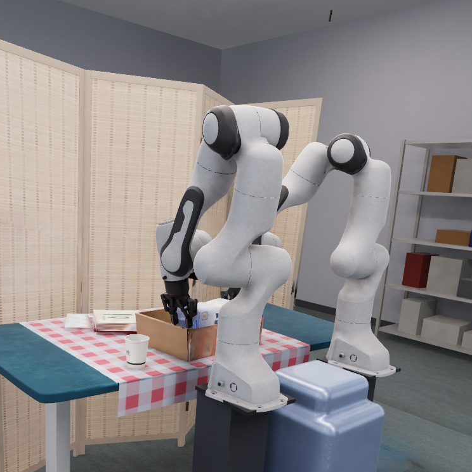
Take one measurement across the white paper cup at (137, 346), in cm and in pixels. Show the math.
True size ≈ 10.6 cm
Endpoints: (137, 334), (137, 368)
Size in the image = 368 - 334 = 34 px
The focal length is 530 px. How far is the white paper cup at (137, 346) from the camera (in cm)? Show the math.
Depth = focal length · true size / size in the image = 530 · 10.6 / 34 = 165.2 cm
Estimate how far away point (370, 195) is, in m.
1.556
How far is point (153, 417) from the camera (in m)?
2.571
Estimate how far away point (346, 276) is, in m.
1.577
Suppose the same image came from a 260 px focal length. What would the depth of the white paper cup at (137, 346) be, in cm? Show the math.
Depth = focal length · true size / size in the image = 260 · 10.6 / 34 = 81.1 cm
